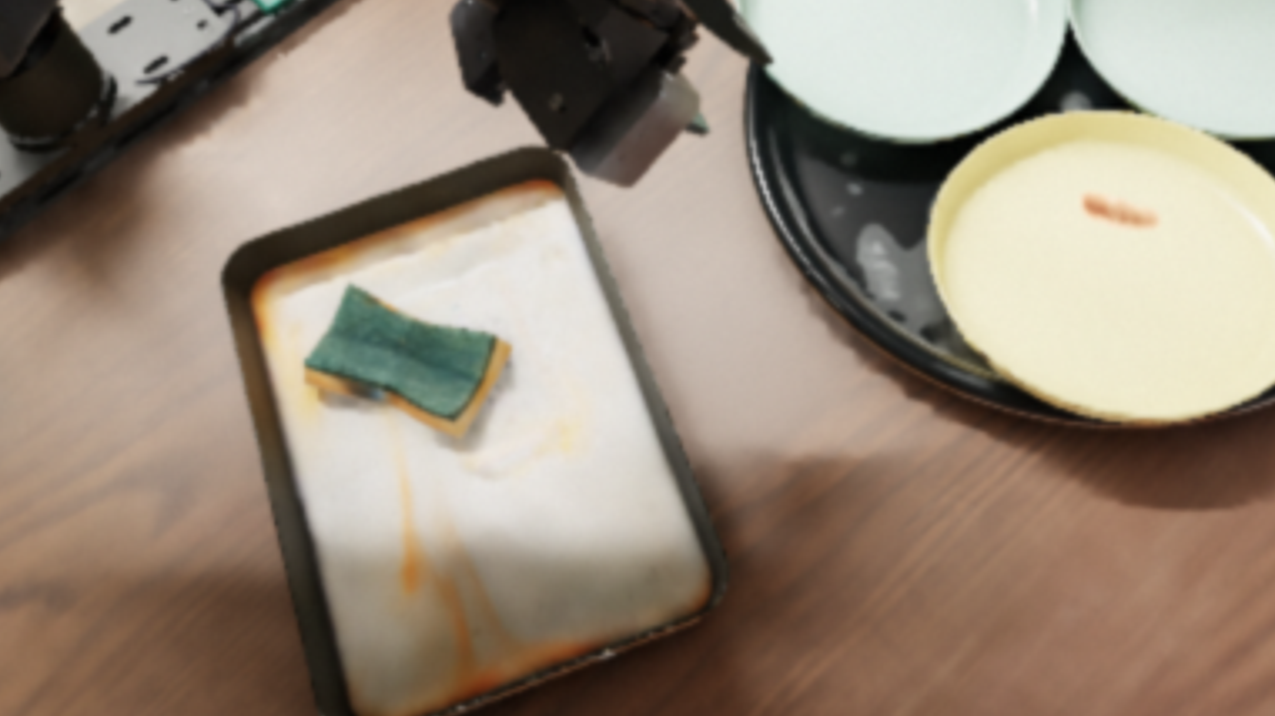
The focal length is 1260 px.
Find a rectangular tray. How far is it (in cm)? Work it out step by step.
Location: (567, 526)
Edges: (356, 204), (541, 682)
Apparent size = sqrt((541 - 356)**2 + (682 - 204)**2) = 513 px
Physical size ~ 26.1 cm
Depth = focal length * physical size / apparent size = 1260 * 26.1 / 513 = 64.1 cm
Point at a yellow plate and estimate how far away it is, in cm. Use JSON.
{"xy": [1172, 289], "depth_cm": 62.0}
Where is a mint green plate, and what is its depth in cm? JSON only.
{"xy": [888, 41], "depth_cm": 70.1}
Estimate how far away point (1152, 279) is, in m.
0.624
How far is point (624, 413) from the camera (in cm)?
61.5
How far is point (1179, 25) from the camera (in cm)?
69.7
